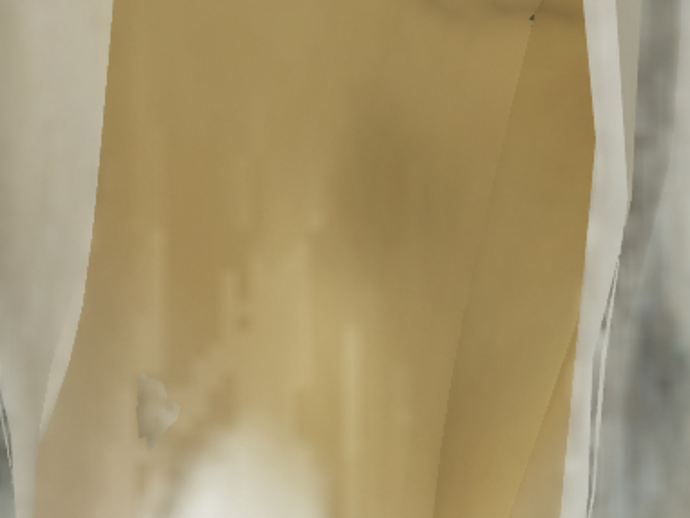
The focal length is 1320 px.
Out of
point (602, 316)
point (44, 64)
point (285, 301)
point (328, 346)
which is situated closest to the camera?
point (602, 316)

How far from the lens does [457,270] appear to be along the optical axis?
1.486ft

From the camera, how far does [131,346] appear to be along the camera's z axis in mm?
285

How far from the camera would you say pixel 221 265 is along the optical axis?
338mm

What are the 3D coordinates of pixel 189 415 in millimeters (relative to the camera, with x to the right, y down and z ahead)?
(-37, 37, 310)

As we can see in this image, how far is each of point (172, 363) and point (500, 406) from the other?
0.144 metres

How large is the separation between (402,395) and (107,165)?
0.174m

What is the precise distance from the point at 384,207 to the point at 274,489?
0.433 feet

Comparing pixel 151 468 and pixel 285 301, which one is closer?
pixel 151 468

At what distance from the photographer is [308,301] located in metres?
0.397

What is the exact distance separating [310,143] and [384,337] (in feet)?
0.227

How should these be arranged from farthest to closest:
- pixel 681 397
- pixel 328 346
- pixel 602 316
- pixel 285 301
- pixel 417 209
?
pixel 417 209 > pixel 328 346 > pixel 285 301 > pixel 681 397 > pixel 602 316

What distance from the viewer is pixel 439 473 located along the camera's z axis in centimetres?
41.3

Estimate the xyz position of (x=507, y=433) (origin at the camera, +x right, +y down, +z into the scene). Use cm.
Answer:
(5.0, 5.4, 40.4)

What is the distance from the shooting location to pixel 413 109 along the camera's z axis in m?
0.476

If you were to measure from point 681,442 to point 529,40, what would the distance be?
0.403 m

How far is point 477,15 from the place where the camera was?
507 millimetres

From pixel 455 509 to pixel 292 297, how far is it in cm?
8.4

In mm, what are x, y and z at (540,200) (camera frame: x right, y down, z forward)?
(69, -21, 463)

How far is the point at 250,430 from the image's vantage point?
13.43 inches

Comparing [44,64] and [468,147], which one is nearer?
[44,64]

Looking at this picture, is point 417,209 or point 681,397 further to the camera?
point 417,209

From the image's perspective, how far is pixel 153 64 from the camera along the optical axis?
0.305 meters
